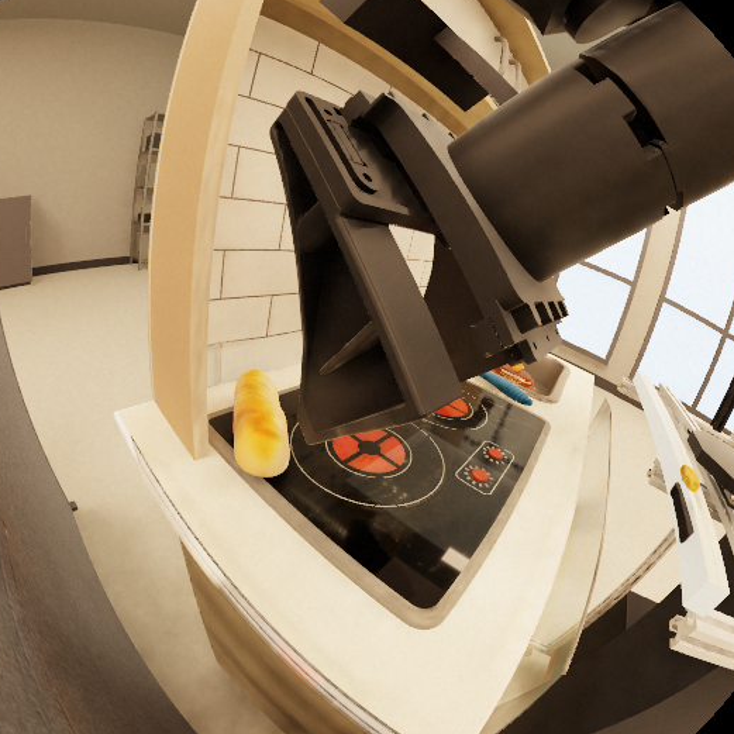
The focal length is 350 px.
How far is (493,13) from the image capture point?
0.707ft

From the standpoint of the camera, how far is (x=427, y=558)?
6.18 inches

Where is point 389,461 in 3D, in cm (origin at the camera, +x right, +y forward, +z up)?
(1.5, 22.5, -6.2)

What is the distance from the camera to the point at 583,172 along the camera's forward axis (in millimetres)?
66

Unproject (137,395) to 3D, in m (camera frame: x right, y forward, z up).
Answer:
(-0.988, 1.273, -0.118)

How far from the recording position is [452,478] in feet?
0.727

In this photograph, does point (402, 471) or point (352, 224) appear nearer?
point (352, 224)

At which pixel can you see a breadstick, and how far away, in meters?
(259, 451), 0.174 meters

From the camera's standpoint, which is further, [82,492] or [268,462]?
[82,492]

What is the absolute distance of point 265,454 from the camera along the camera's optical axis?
17.5cm

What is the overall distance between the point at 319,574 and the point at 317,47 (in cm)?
35.0

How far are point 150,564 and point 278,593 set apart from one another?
0.837 m

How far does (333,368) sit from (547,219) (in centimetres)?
7.9

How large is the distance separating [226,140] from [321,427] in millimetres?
131

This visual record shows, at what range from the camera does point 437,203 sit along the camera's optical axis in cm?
8.4

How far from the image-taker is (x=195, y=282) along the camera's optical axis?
14.4 cm

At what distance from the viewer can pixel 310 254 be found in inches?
4.10
